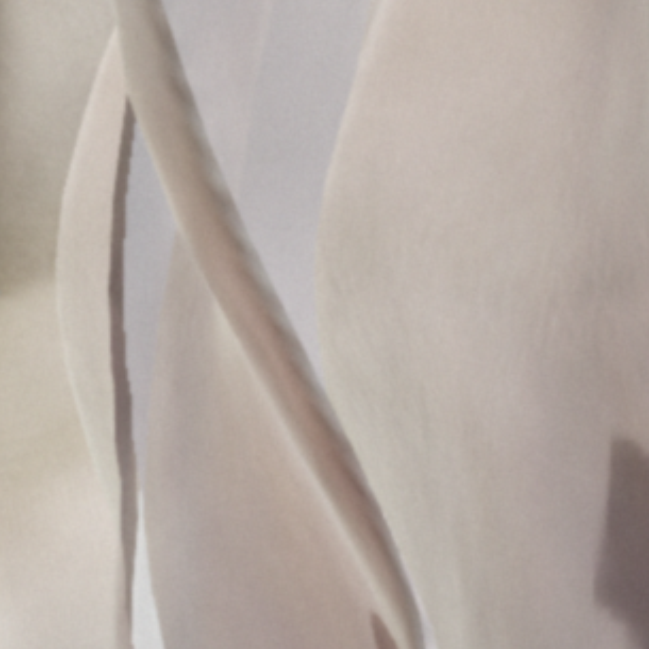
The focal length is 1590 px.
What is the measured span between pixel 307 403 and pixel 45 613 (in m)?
0.371

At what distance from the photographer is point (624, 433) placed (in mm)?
212

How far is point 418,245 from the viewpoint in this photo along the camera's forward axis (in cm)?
27.0

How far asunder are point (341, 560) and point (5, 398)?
323 mm

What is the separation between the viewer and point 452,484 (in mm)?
270

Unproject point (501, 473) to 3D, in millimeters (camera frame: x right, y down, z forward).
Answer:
(27, 23, 248)

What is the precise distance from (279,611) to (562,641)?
51mm

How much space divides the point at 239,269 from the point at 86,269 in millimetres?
154

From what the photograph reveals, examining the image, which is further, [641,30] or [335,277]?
[335,277]

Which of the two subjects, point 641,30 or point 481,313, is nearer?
point 641,30

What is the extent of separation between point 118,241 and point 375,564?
0.310 ft

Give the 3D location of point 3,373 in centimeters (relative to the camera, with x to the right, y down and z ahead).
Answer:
(-9.6, 1.4, 48.1)

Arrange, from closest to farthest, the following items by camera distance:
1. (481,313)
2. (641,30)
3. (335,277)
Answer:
(641,30), (481,313), (335,277)

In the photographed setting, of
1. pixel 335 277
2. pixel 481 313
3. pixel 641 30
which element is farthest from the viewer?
pixel 335 277

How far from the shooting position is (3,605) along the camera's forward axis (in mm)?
482

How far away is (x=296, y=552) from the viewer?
18.8 cm

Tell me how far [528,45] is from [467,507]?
0.076 metres

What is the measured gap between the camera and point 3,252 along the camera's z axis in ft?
1.569

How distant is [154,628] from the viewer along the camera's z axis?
21.5cm

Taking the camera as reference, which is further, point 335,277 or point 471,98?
point 335,277

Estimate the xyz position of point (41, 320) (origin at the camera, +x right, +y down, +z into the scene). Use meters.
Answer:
(-0.085, -0.001, 0.478)

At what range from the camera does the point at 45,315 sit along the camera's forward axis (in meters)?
0.478

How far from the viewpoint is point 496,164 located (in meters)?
0.256
